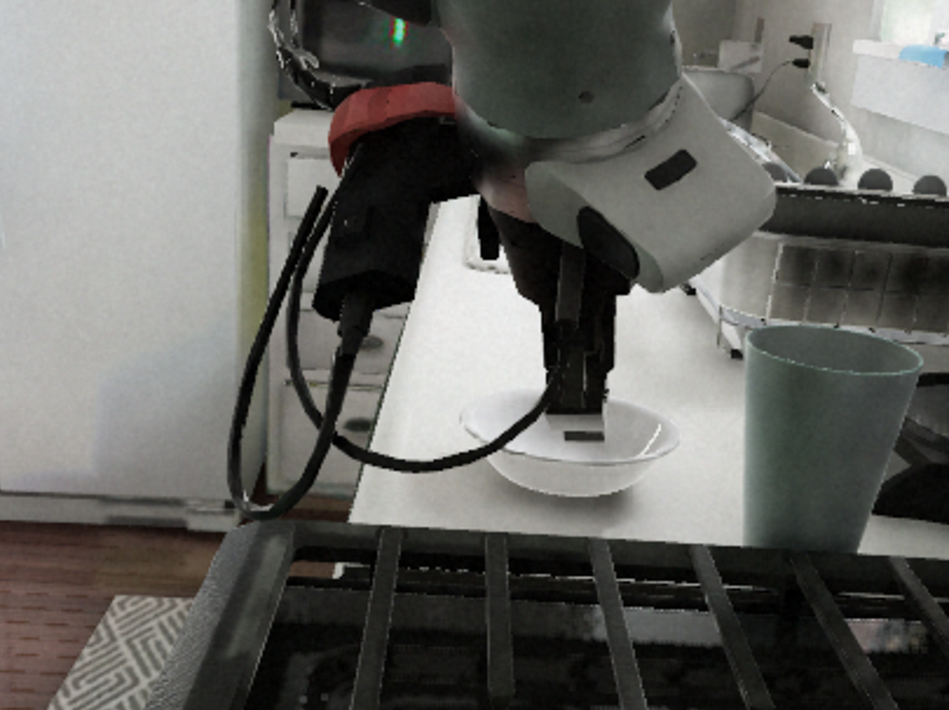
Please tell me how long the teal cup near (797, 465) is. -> 12.3 cm.
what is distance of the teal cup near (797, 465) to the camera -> 60.1 cm.
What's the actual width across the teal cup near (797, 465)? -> 7.5 cm.
